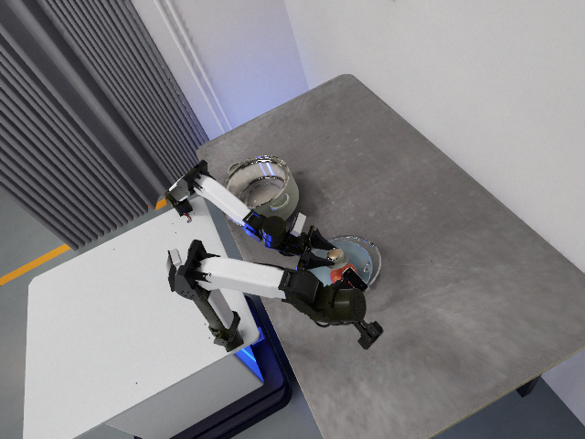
Looking at the surface at <103, 204> and the surface at <432, 352>, what sits nearer the lens is the surface at <432, 352>.
The estimated depth of the surface at <63, 176> from the camera is 7.7 ft.
From the viewpoint of this photo, the surface at <131, 112> is 7.4 ft away.
Of the two, the surface at <415, 273> and the surface at <260, 345>, the farther is the surface at <260, 345>.
A straight line from the surface at <63, 176> to the surface at <131, 112> would be 1.8 ft long.
Taking depth into account, the surface at <183, 62> and the surface at <260, 345> are 5.0 ft apart.
